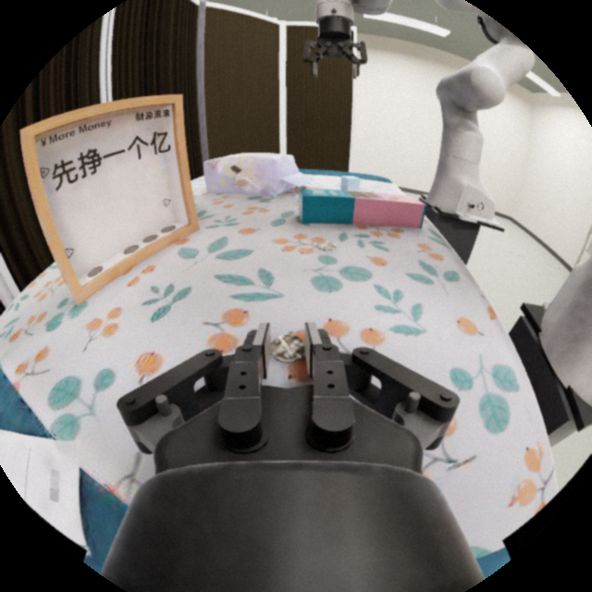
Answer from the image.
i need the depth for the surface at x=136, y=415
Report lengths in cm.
~6.3 cm
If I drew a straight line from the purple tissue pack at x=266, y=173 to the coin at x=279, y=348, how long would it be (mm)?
~427 mm
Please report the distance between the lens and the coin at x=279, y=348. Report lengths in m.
~0.162 m
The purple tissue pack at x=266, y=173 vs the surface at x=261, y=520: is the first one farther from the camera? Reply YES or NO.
YES
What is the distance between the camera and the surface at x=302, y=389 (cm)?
~8.5 cm
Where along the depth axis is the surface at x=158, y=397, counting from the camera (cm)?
~7.2 cm
